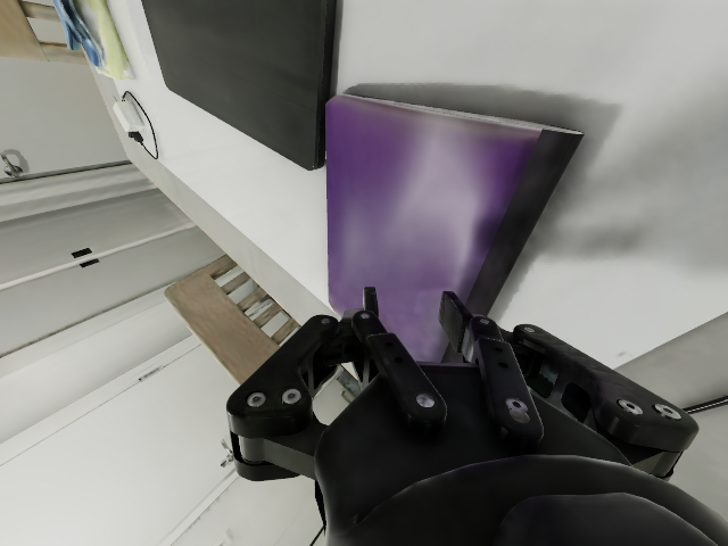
depth to point (x=430, y=332):
25.0 cm
depth to point (x=482, y=173):
15.6 cm
depth to point (x=432, y=329):
24.6 cm
shift to point the jaws at point (x=430, y=332):
right: 3.6 cm; down: 6.3 cm
